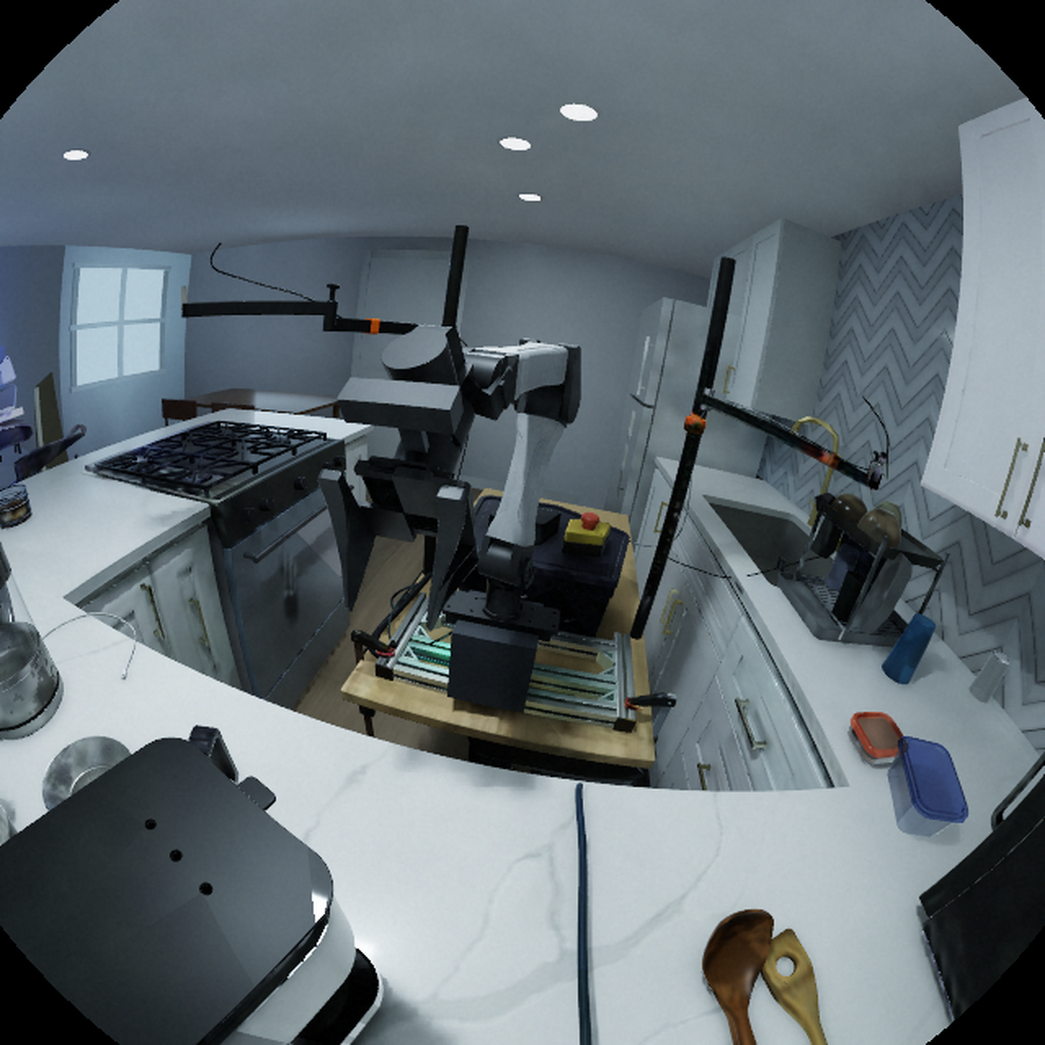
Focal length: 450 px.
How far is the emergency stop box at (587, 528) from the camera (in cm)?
99.4
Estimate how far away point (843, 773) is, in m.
0.478
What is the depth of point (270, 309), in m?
0.619
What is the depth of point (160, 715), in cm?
41.3
